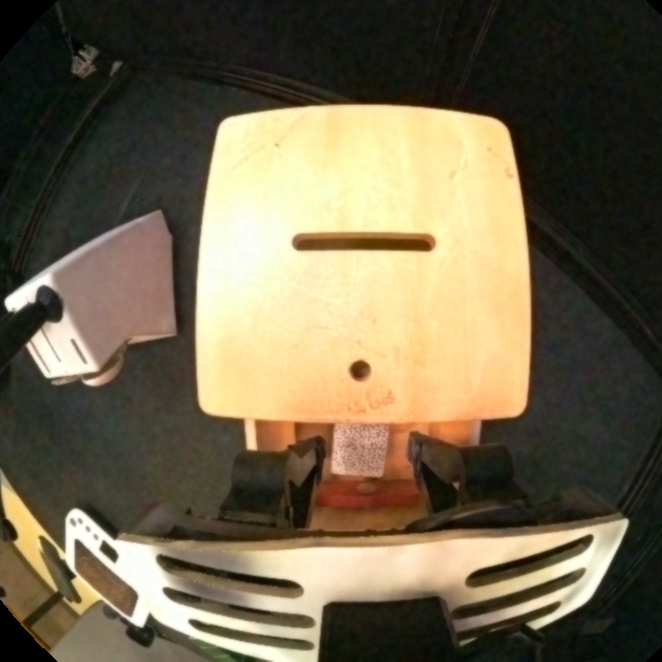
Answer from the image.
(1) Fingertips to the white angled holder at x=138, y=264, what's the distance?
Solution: Approx. 0.199 meters
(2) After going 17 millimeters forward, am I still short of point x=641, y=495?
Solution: Yes
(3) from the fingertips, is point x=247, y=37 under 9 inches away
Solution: No
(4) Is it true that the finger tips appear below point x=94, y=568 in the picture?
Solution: No
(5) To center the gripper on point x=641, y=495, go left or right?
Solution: Right
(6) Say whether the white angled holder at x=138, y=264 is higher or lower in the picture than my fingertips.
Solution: Higher
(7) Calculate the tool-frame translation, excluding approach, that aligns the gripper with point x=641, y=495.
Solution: Right by 0.338 meters / down by 0.132 meters
